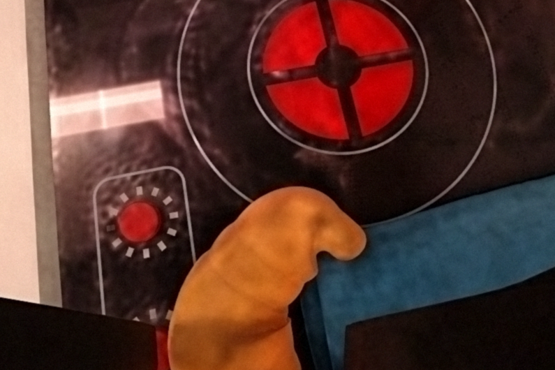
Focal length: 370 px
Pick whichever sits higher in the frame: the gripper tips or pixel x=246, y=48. pixel x=246, y=48
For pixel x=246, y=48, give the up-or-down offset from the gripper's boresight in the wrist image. up 7 cm
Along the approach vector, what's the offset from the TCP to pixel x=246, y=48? approximately 5 cm
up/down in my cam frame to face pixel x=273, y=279 up
